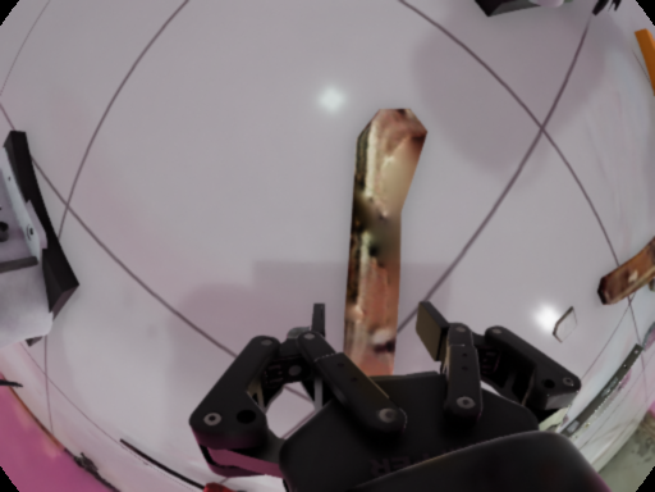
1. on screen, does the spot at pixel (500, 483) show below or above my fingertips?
In the 2D image, the spot at pixel (500, 483) is below the fingertips.
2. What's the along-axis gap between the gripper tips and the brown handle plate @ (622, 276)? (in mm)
8 mm.
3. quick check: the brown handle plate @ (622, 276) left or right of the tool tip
Right, no doubt.
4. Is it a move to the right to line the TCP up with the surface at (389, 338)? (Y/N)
Y
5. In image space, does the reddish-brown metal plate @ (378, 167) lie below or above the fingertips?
In the image, the reddish-brown metal plate @ (378, 167) is above the fingertips.
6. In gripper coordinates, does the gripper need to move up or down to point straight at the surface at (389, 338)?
Go down.
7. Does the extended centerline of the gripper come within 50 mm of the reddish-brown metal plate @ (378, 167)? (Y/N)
N
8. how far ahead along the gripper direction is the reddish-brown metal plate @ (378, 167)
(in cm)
1.2 cm forward.
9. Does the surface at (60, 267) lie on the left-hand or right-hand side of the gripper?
Looks like left.
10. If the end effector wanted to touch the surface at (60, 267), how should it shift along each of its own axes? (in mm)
It's 281 mm left, 22 mm up and 8 mm forward.
